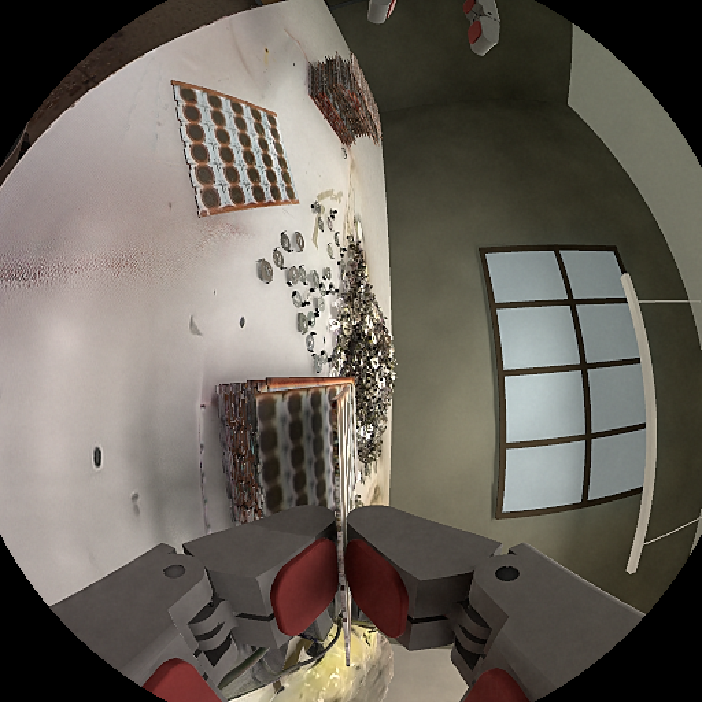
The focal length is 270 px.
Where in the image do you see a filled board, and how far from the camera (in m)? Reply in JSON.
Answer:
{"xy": [355, 70], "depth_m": 0.273}

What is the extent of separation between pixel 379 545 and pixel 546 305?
5.677 feet

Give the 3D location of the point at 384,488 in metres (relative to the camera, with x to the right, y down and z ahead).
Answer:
(0.073, 0.301, 0.543)

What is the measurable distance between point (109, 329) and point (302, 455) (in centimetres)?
14.5

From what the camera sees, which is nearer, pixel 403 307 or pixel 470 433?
pixel 470 433

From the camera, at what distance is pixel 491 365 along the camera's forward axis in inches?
55.06

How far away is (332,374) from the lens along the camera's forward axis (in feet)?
1.045

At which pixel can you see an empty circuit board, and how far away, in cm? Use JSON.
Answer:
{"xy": [337, 469], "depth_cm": 6.9}

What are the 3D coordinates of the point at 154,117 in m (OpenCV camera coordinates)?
(-0.123, -0.146, 0.093)

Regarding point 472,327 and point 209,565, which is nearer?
point 209,565

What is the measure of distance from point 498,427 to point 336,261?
135.9 centimetres

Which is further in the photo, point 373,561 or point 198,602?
point 373,561

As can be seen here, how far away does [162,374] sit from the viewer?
0.122m

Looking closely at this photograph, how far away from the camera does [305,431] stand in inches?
7.35

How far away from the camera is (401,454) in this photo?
145.7 centimetres

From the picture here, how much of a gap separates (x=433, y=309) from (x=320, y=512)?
163.2 cm

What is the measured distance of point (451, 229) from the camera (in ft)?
5.531

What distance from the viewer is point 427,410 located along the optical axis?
4.824 ft

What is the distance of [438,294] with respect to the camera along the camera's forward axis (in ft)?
5.296
